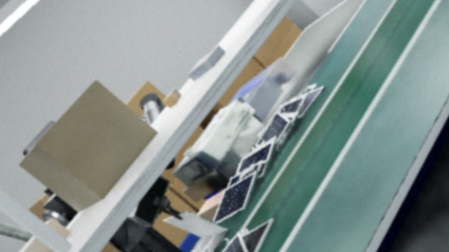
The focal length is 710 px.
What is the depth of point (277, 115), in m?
2.74
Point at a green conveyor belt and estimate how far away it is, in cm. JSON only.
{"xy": [413, 11], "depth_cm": 250.3}
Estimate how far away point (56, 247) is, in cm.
153.6
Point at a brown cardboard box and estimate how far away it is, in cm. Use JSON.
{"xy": [86, 143], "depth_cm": 175.0}
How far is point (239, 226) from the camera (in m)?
2.29
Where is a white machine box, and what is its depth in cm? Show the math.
Position in the image: (225, 137)
Edge pixels: (184, 184), (244, 101)
Size in pixels = √((244 - 184)² + (184 - 101)²) = 102 px
Actual size ≈ 42.8 cm
Distance from the camera = focal length · actual size / size in pixels = 710 · 42.8 / 102 = 297.9 cm
